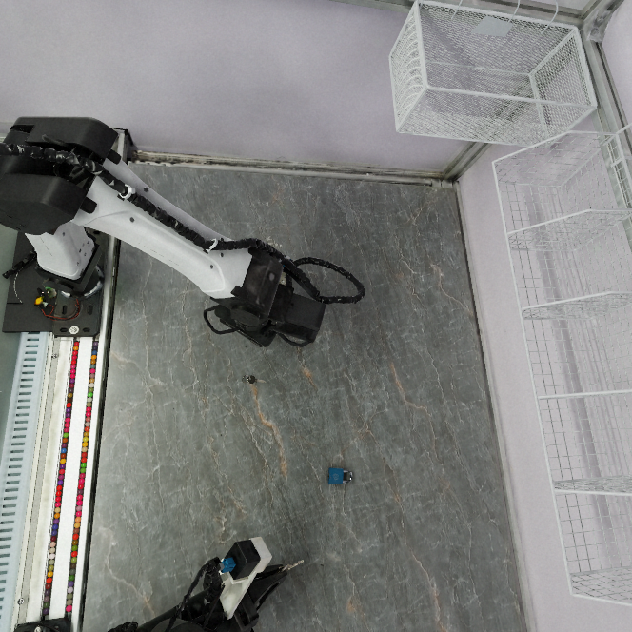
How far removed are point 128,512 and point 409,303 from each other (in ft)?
2.03

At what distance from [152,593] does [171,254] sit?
21.31 inches

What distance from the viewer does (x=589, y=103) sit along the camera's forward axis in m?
0.60

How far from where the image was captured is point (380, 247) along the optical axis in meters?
0.89

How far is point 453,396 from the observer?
83.3 centimetres

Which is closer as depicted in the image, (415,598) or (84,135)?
(84,135)

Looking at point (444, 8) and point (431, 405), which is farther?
point (431, 405)

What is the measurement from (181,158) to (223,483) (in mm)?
663

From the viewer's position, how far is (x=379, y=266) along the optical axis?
2.865ft

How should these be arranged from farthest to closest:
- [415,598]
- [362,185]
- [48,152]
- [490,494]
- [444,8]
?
[362,185], [490,494], [415,598], [444,8], [48,152]

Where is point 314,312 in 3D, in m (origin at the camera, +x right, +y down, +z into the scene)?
(-0.002, -0.005, 0.563)

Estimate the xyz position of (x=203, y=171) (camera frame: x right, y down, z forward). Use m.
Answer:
(-0.229, -0.294, 0.849)

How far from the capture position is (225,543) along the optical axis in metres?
0.69

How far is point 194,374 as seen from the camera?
747mm

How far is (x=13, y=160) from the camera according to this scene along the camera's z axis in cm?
37.2

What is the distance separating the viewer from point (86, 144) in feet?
1.17

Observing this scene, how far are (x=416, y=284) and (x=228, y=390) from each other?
1.420 ft

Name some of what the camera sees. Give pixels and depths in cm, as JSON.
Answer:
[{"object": "white mesh basket", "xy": [502, 29], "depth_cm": 60.1}]
